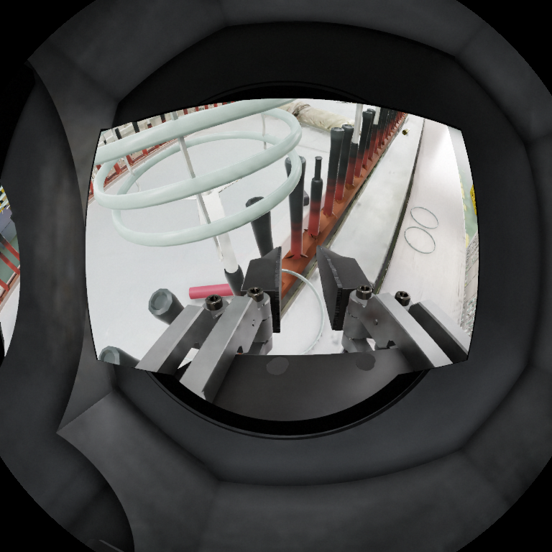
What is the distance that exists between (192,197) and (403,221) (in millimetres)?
707

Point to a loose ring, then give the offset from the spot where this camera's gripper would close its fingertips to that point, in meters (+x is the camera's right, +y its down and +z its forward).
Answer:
(315, 341), offset (0.034, 0.094, 0.130)

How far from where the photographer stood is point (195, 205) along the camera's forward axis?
422mm

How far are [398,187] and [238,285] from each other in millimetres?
465

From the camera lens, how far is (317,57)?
0.038ft

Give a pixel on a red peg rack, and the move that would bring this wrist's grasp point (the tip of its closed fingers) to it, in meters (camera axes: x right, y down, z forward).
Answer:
[340,183], offset (0.092, -0.137, 0.209)

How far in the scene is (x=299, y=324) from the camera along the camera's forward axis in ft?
0.938

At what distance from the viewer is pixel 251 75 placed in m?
0.012

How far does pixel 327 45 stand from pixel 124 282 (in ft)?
1.335

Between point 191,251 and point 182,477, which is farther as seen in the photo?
point 191,251

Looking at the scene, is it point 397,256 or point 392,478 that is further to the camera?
point 397,256

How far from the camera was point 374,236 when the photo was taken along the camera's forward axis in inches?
14.41

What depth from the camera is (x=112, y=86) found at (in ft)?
0.033

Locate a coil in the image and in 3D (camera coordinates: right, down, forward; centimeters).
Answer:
(208, 193), at (-3.8, -4.7, 12.0)

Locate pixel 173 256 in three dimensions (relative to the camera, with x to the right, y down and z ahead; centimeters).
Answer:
(-16.8, -3.1, 34.7)

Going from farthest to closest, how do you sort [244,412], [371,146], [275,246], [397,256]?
[397,256], [371,146], [275,246], [244,412]

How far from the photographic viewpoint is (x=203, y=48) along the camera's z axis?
0.012 metres

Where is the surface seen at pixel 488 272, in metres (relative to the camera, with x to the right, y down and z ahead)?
(0.016, 0.000, 0.012)

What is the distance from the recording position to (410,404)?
1.3 centimetres

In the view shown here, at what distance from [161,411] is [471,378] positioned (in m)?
0.025
